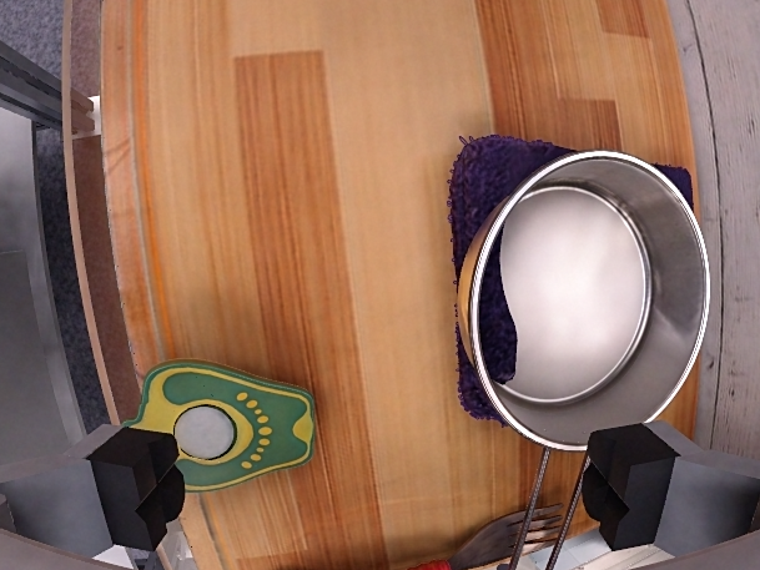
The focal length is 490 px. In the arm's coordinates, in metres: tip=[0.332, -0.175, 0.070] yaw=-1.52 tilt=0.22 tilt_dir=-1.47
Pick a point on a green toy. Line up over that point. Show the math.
Green toy: pixel (189, 396)
Spot straight below the gripper: (332, 357)
Offset right in the image: about -0.045 m
Offset up in the image: about -0.005 m
Image right, in the arm's axes = (cos(yaw), sin(yaw)) = (cos(-1.52), sin(-1.52)) = (0.051, -0.999)
Image up, in the arm's axes = (-sin(yaw), cos(yaw)) = (0.999, 0.051)
Move = offset right * image right + offset up * image up = -0.045 * (0.051, -0.999) + (-0.005) * (0.999, 0.051) = (-0.007, 0.045) m
Target = tip + move = (0.332, -0.175) + (-0.007, 0.045) = (0.325, -0.130) m
Distance to move = sqrt((-0.007)^2 + 0.045^2) = 0.046 m
Lined up to begin with (within 0.02 m)? 0.046 >= 0.02, so no
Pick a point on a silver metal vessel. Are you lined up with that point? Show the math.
Silver metal vessel: pixel (613, 289)
Spot straight below the gripper: (332, 357)
Offset right in the image: about 0.106 m
Offset up in the image: about 0.019 m
Image right, in the arm's axes = (cos(yaw), sin(yaw)) = (cos(-1.52), sin(-1.52)) = (0.051, -0.999)
Image up, in the arm's axes = (-sin(yaw), cos(yaw)) = (0.999, 0.051)
Move = offset right * image right + offset up * image up = 0.106 * (0.051, -0.999) + 0.019 * (0.999, 0.051) = (0.024, -0.105) m
Target = tip + move = (0.332, -0.175) + (0.024, -0.105) = (0.356, -0.280) m
Distance to move = sqrt(0.024^2 + (-0.105)^2) = 0.108 m
Lined up (within 0.02 m)? 0.108 >= 0.02, so no
